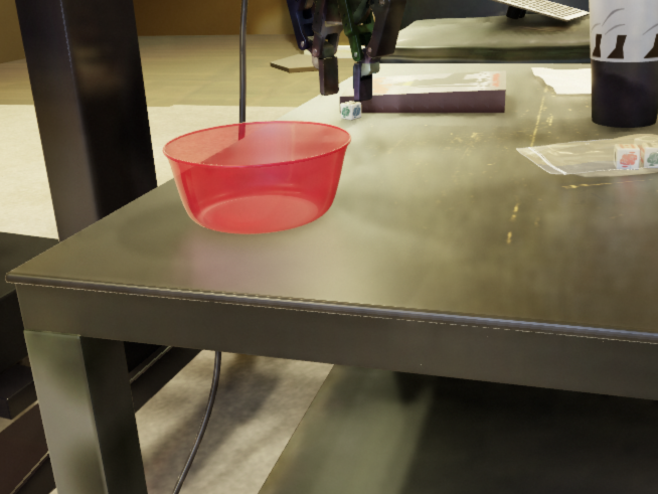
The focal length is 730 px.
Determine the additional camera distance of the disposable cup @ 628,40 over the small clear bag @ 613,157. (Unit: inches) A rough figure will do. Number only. 4
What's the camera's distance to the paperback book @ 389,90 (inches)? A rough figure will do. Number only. 31
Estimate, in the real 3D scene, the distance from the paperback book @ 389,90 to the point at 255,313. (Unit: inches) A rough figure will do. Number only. 18
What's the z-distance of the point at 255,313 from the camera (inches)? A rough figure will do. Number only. 15
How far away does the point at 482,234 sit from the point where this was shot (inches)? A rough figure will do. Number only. 17
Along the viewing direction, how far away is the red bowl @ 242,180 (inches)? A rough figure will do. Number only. 17
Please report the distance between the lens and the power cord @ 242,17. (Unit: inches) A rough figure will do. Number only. 33
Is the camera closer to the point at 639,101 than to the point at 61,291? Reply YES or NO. NO.
